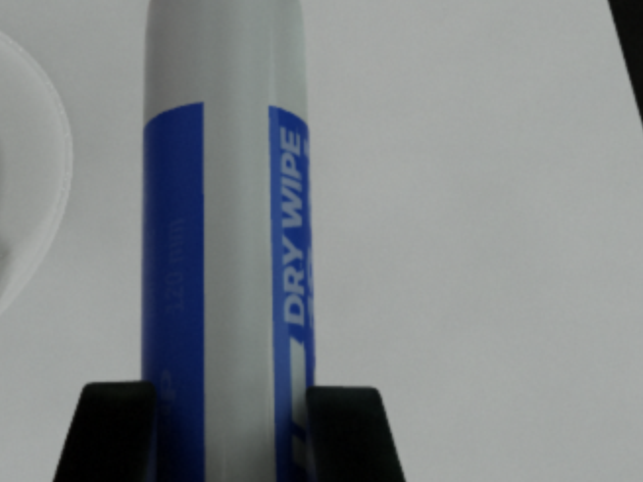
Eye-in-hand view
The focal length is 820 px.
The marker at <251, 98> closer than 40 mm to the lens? no
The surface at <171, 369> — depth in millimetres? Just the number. 75
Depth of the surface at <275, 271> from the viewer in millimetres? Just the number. 78
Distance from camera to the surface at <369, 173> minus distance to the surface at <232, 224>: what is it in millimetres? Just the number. 182
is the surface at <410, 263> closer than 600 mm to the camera yes
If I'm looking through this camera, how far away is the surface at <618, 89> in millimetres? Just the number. 260
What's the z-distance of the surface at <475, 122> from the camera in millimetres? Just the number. 258
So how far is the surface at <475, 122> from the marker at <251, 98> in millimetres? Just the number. 186
